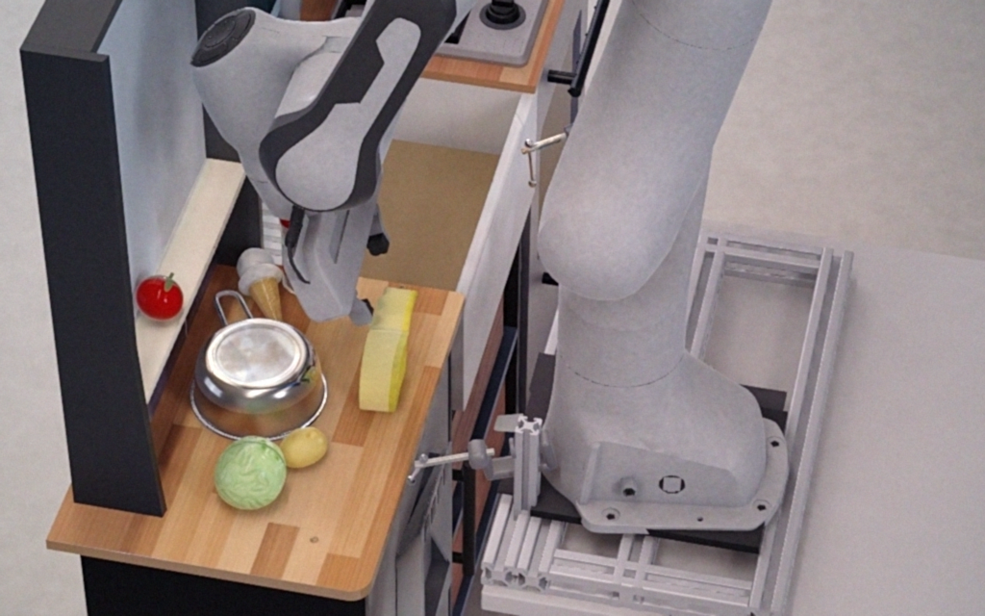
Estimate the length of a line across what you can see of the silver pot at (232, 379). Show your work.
Actual span ≈ 12.6 cm
Edges: (198, 356), (327, 391)
Span in the image = √((327 − 198)² + (391 − 356)²) = 134 px
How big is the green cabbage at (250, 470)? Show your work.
Actual span ≈ 6.4 cm
Edges: (250, 436), (250, 509)
Span in the image = 509 − 436 = 73 px
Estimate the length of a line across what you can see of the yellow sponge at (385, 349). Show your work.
Actual span ≈ 11.8 cm
Edges: (377, 410), (395, 287)
Span in the image = √((395 − 377)² + (410 − 287)²) = 124 px
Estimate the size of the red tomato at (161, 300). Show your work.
Actual span ≈ 4.2 cm
Edges: (149, 276), (170, 319)
Span in the image = √((170 − 149)² + (319 − 276)²) = 48 px
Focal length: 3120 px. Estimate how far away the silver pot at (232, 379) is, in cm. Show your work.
Depth = focal length × actual span ÷ span in the image = 3120 × 12.6 ÷ 134 = 293.4 cm
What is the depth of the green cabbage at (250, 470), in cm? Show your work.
Depth = focal length × actual span ÷ span in the image = 3120 × 6.4 ÷ 73 = 273.5 cm
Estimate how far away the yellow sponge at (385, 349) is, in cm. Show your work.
Depth = focal length × actual span ÷ span in the image = 3120 × 11.8 ÷ 124 = 296.9 cm
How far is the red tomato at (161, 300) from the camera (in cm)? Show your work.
Depth = focal length × actual span ÷ span in the image = 3120 × 4.2 ÷ 48 = 273.0 cm
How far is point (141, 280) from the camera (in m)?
2.757
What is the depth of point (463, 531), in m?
3.108
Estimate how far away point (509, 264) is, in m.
3.217
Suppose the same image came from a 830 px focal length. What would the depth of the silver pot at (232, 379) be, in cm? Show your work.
Depth = focal length × actual span ÷ span in the image = 830 × 12.6 ÷ 134 = 78.0 cm
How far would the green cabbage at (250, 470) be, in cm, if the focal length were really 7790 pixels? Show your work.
Depth = focal length × actual span ÷ span in the image = 7790 × 6.4 ÷ 73 = 683.0 cm
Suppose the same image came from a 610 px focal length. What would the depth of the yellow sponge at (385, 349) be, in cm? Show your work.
Depth = focal length × actual span ÷ span in the image = 610 × 11.8 ÷ 124 = 58.0 cm
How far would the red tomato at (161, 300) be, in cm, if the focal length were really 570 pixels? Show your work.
Depth = focal length × actual span ÷ span in the image = 570 × 4.2 ÷ 48 = 49.9 cm
